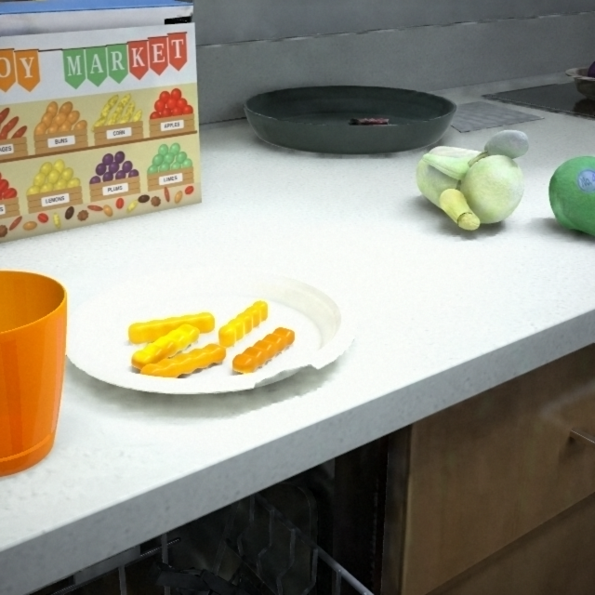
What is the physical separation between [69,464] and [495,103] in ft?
3.28

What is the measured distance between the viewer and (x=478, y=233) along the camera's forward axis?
72.3 cm

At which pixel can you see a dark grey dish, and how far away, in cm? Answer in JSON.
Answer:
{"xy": [285, 109], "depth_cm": 114.0}

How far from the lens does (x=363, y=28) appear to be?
121.3cm

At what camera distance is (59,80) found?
26.81 inches

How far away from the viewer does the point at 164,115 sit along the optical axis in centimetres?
74.8

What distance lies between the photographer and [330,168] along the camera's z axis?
0.92 m

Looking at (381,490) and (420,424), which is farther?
(381,490)

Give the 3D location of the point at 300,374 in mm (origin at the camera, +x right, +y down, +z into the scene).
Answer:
(2, 44, 496)

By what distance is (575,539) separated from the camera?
0.72 meters

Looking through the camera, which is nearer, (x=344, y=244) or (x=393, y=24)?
(x=344, y=244)

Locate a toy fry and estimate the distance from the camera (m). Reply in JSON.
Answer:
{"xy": [188, 359], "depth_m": 0.485}

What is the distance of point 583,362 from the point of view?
0.63 metres

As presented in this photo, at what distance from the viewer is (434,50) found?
1.29m

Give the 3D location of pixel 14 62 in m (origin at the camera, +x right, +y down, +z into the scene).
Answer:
(-0.215, -0.178, 0.655)

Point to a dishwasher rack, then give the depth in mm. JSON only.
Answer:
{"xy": [206, 583], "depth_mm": 556}

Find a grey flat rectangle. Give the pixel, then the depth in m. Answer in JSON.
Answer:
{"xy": [465, 113], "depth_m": 1.174}

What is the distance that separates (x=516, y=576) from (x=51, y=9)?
0.57 m

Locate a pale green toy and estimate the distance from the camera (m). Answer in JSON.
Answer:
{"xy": [456, 188], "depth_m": 0.732}

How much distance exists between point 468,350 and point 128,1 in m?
0.43

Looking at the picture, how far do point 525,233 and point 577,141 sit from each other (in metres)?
0.37

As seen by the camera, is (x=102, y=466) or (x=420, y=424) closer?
(x=102, y=466)
